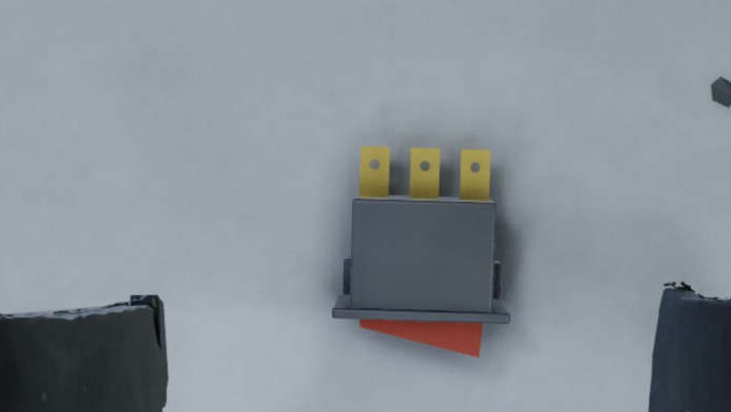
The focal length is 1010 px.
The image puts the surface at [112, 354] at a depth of 3.2 inches.
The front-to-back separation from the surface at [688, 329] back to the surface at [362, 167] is 3.1 inches.
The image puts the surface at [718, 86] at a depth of 6.4 inches.
